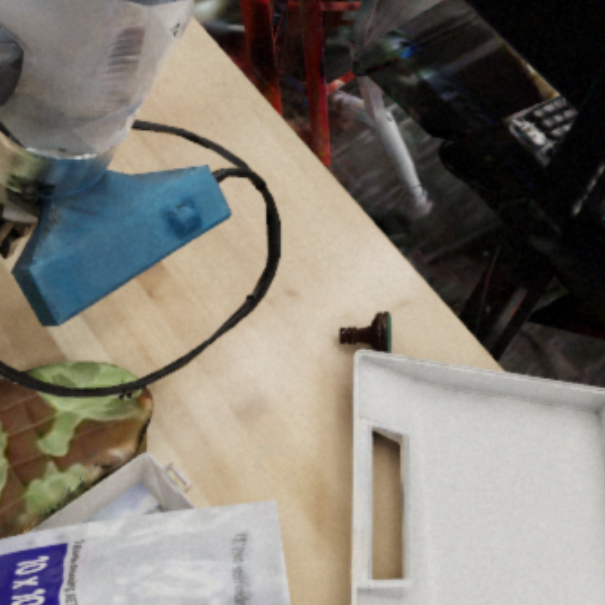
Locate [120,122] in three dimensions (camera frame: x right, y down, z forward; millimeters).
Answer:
(-94, -93, 542)

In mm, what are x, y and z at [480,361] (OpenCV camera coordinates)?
(137, 45, 819)

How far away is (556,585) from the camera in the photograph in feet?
2.369

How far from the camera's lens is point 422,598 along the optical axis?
693mm

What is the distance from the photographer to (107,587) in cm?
59.2

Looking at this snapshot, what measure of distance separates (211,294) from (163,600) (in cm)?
26.8

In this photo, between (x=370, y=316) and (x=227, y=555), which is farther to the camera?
(x=370, y=316)

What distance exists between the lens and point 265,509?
25.17 inches

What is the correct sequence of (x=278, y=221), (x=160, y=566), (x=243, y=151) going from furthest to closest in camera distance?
(x=243, y=151), (x=278, y=221), (x=160, y=566)

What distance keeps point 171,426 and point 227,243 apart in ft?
0.555

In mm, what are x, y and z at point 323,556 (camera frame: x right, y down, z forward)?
(13, 166, 699)

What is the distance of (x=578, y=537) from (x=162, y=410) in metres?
0.302

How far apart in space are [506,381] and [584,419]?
0.235 feet

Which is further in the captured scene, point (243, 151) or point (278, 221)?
point (243, 151)

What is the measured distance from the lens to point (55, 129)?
0.527 meters

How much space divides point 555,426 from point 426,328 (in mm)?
120

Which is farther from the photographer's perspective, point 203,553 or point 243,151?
point 243,151

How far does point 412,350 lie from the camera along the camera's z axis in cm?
81.0

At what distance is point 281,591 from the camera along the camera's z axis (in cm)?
61.5

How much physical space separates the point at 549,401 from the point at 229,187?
11.98 inches

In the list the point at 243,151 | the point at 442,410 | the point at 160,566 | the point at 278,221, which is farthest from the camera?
the point at 243,151

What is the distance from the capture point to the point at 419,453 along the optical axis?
755 millimetres

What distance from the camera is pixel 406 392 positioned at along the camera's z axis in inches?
30.71
